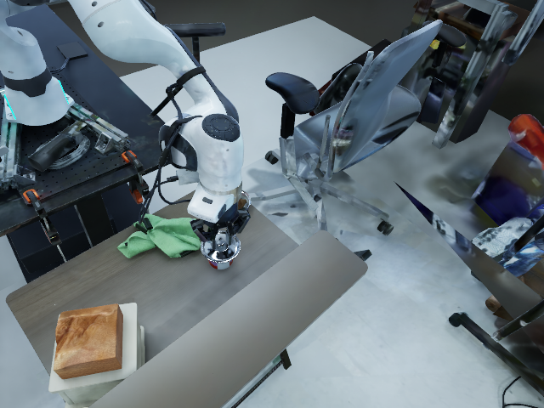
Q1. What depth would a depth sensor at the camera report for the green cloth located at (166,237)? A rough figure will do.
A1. That's 3 ft.

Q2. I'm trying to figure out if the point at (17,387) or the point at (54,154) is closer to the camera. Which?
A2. The point at (54,154) is closer to the camera.

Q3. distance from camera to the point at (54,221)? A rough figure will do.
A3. Maybe 5 ft.

